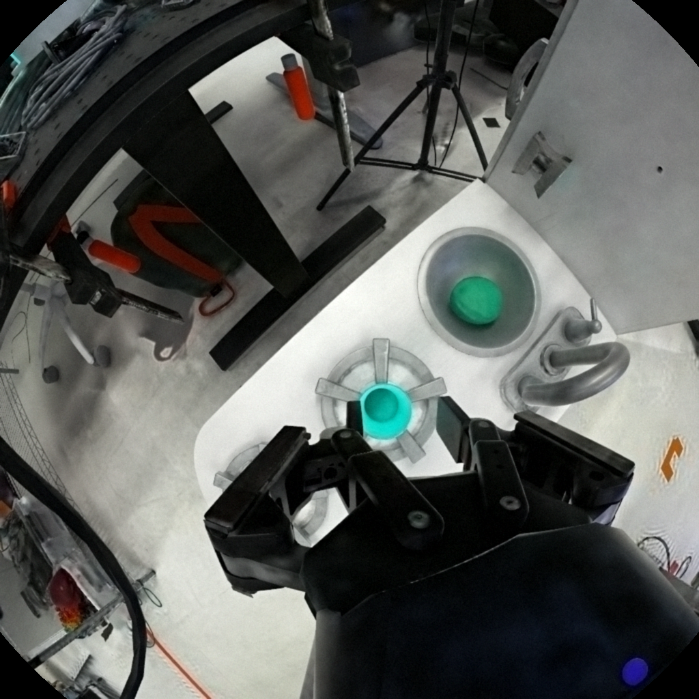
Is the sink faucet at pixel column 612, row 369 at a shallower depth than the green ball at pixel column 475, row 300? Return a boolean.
true
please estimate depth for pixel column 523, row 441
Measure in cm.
11.3
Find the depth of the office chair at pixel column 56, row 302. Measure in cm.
72.2
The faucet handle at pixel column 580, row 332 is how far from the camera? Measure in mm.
291
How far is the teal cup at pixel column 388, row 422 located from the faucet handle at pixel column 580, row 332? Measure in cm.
24.9
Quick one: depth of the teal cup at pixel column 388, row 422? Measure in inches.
12.4
